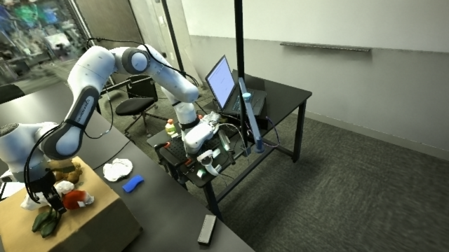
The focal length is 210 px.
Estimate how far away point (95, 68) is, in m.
0.736
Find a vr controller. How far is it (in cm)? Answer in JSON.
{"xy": [208, 159], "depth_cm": 108.2}
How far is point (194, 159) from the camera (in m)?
1.218
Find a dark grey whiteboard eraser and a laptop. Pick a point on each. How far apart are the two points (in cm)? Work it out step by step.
Dark grey whiteboard eraser: at (209, 222), depth ~ 93.1 cm
Laptop: at (225, 85), depth ~ 151.3 cm
Gap across the image ~ 73.4 cm
Depth gap = 151.3 - 93.1 = 58.2 cm
Distance = sqrt(gap across the image**2 + depth gap**2) = sqrt(73.4**2 + 58.2**2) = 93.7 cm
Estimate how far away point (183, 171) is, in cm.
117.7
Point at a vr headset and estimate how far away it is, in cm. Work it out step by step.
Position in the image: (203, 136)
Opposite edges: (185, 152), (209, 125)
Span in pixels = sqrt((209 - 185)**2 + (152 - 125)**2) = 36 px
Actual span ~ 18.9 cm
Distance from the camera = focal length * actual span / span in pixels = 210 * 18.9 / 36 = 110.2 cm
